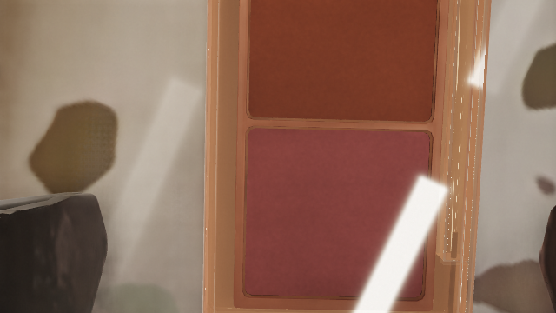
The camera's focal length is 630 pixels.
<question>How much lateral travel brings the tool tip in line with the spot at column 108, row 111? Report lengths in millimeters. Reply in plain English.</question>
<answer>The lateral move that lines the hand up with the spot at column 108, row 111 is 37 mm left.</answer>
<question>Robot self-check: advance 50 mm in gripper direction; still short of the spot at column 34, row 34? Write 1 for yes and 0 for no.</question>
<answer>0</answer>
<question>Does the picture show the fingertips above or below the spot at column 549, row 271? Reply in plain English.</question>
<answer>The fingertips appear above the spot at column 549, row 271 in the picture.</answer>
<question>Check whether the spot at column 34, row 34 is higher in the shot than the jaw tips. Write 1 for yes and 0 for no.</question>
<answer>1.</answer>
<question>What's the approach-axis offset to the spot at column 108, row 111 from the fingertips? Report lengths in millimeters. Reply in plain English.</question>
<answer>Moving straight along its axis, the tool tip reaches the level of the spot at column 108, row 111 after 25 mm.</answer>
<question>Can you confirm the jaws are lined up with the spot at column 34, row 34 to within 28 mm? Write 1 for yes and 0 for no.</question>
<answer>0</answer>
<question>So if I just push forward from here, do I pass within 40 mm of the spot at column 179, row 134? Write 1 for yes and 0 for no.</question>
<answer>1</answer>
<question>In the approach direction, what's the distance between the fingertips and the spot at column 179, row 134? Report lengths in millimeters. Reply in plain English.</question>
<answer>For the fingertips to be even with the spot at column 179, row 134, the arm must advance 22 mm.</answer>
